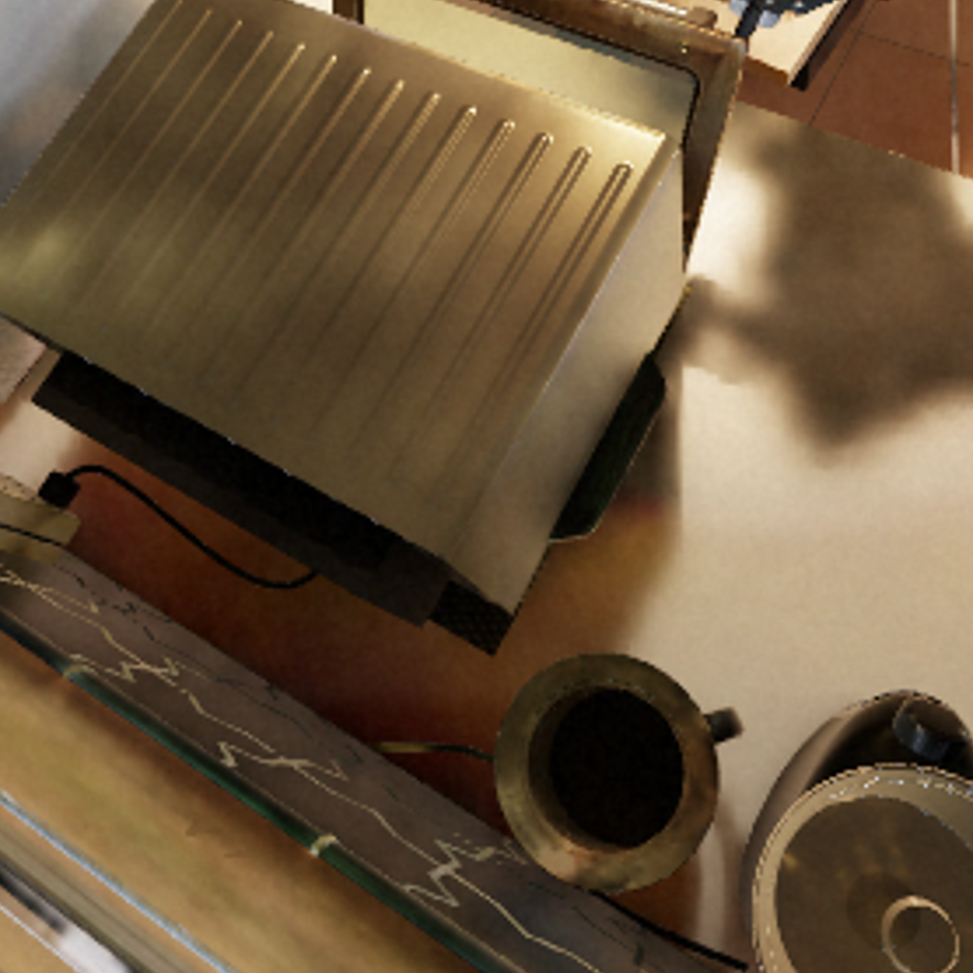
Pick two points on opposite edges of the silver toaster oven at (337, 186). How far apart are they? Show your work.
Actual size ≈ 48.0 cm
Edge pixels: (115, 54), (664, 381)
Size in pixels = √((664 - 115)² + (381 - 54)²) = 639 px
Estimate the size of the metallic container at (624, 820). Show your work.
Actual size ≈ 12.7 cm
Edge pixels: (555, 874), (658, 668)
Size in pixels = √((658 - 555)² + (874 - 668)²) = 230 px
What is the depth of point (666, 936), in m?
0.692
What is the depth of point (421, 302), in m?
0.617
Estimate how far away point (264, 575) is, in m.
0.847
